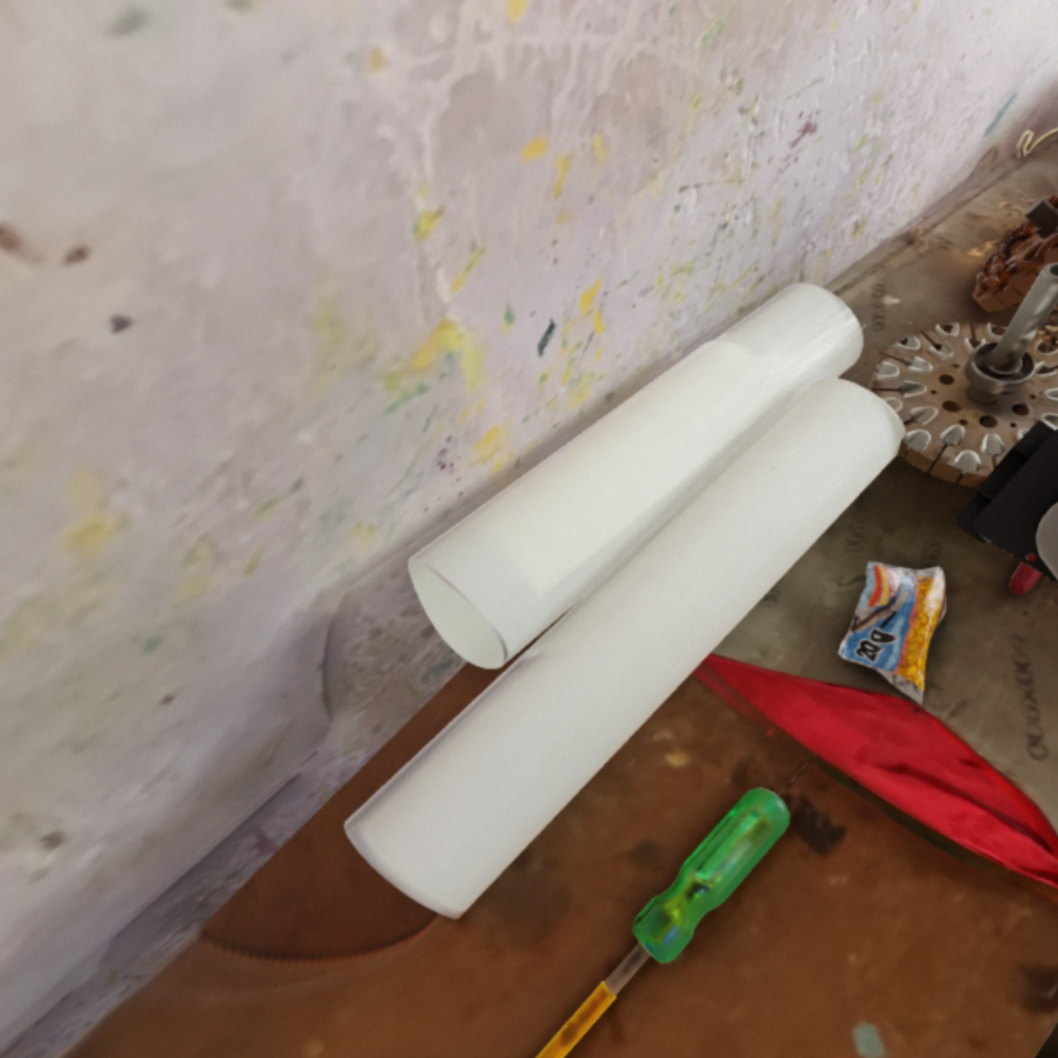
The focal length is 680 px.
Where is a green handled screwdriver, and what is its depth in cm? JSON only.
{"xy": [716, 861], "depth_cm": 35.4}
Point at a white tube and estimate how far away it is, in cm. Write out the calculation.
Pixel: (653, 642)
Edges: (389, 882), (890, 407)
Size in the image = √((890 - 389)² + (882 - 407)²) = 690 px
Real size ≈ 39.8 cm
Distance = focal length · real size / size in the image = 680 · 39.8 / 690 = 39.2 cm
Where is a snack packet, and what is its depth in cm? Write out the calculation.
Pixel: (893, 611)
Edges: (854, 615), (932, 636)
Size in the image = √((932 - 854)² + (636 - 615)²) = 81 px
Real size ≈ 4.7 cm
Distance = focal length · real size / size in the image = 680 · 4.7 / 81 = 39.5 cm
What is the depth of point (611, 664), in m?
0.364
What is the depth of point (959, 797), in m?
0.368
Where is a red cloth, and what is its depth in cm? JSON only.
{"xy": [839, 724], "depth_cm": 40.1}
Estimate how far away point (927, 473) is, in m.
0.478
